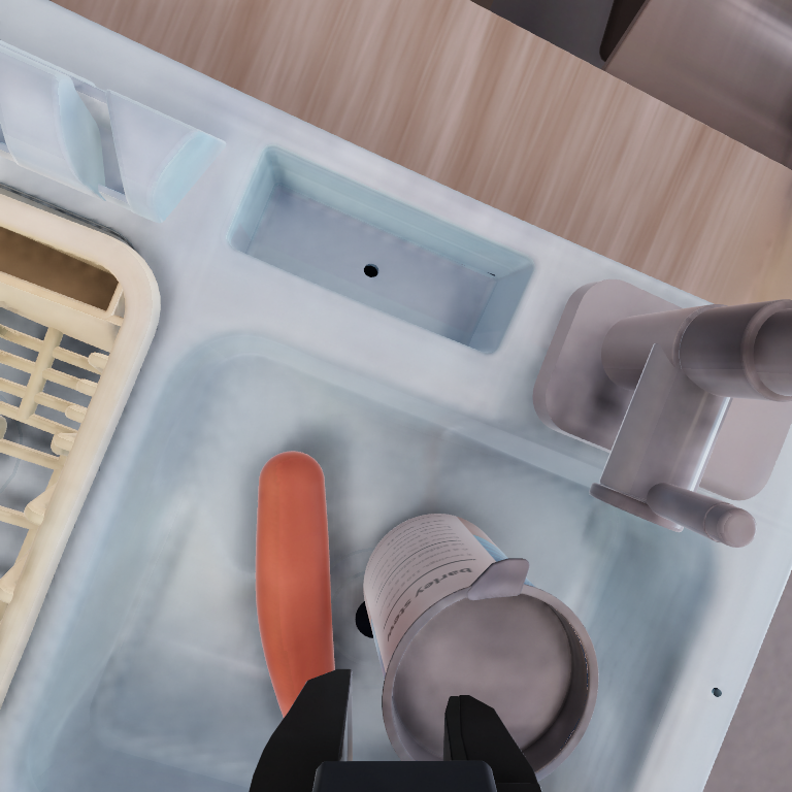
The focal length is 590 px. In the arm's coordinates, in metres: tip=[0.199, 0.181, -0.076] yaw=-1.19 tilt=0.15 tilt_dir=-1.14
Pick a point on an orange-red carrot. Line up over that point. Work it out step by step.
Orange-red carrot: pixel (301, 502)
Where the gripper would land: (392, 713)
Offset right in the image ≈ -0.026 m
Offset up in the image ≈ 0.048 m
Image right, in the arm's axes = (cos(yaw), sin(yaw)) = (cos(-1.19), sin(-1.19)) = (0.372, -0.928)
Image up, in the arm's axes = (-sin(yaw), cos(yaw)) = (0.928, 0.372)
Move = offset right · image right + offset up · image up = -0.026 · (0.372, -0.928) + 0.048 · (0.928, 0.372) = (0.035, 0.042) m
New position = tip + move = (0.199, 0.181) + (0.035, 0.042) = (0.234, 0.223) m
Length of the move = √(0.035² + 0.042²) = 0.055 m
Lined up before the move (within 0.02 m)? 0.055 ≥ 0.02, so no
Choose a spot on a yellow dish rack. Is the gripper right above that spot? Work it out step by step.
Yellow dish rack: pixel (87, 299)
Where the gripper would land: (392, 713)
Offset right in the image ≈ -0.100 m
Offset up in the image ≈ 0.122 m
Image right, in the arm's axes = (cos(yaw), sin(yaw)) = (cos(-1.19), sin(-1.19)) = (0.372, -0.928)
Image up, in the arm's axes = (-sin(yaw), cos(yaw)) = (0.928, 0.372)
Move = offset right · image right + offset up · image up = -0.100 · (0.372, -0.928) + 0.122 · (0.928, 0.372) = (0.076, 0.138) m
New position = tip + move = (0.199, 0.181) + (0.076, 0.138) = (0.275, 0.319) m
Length of the move = √(0.076² + 0.138²) = 0.158 m
Lined up (within 0.02 m)? 0.158 ≥ 0.02, so no
